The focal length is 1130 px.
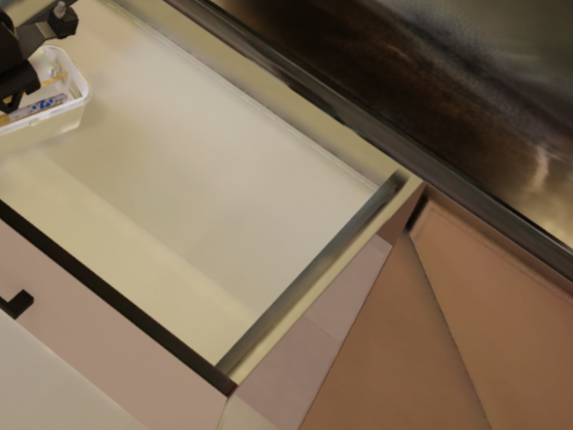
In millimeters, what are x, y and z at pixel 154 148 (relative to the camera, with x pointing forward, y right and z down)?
(1371, -161, -81)

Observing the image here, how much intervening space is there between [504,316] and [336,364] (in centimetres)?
34.6

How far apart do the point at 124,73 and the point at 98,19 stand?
0.323 feet

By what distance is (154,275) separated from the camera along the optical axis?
1268mm

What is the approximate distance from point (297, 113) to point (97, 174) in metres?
0.279

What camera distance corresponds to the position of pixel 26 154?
52.23 inches

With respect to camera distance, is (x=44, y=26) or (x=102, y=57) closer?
(x=44, y=26)

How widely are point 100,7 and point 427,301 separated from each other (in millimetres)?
573

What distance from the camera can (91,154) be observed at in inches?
53.01

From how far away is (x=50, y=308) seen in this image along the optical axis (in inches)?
44.89

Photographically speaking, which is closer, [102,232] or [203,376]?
[203,376]

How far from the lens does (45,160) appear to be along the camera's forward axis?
4.355ft

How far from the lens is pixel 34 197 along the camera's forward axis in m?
1.294

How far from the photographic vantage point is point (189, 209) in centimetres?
133.0

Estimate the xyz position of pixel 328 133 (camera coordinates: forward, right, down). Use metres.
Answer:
(1.443, 0.054, -0.103)

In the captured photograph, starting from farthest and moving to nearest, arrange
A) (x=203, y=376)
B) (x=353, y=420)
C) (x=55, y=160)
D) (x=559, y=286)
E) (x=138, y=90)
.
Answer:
1. (x=353, y=420)
2. (x=138, y=90)
3. (x=55, y=160)
4. (x=559, y=286)
5. (x=203, y=376)

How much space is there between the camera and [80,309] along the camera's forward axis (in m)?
1.099

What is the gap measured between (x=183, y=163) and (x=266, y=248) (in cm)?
15.1

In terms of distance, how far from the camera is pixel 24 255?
3.614ft

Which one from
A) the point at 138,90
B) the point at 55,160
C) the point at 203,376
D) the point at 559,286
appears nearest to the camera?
the point at 203,376

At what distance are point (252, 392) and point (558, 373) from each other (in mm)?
608

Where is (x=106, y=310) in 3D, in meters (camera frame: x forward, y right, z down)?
(1.066, -0.170, 0.090)

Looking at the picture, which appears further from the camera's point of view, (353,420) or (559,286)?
(353,420)
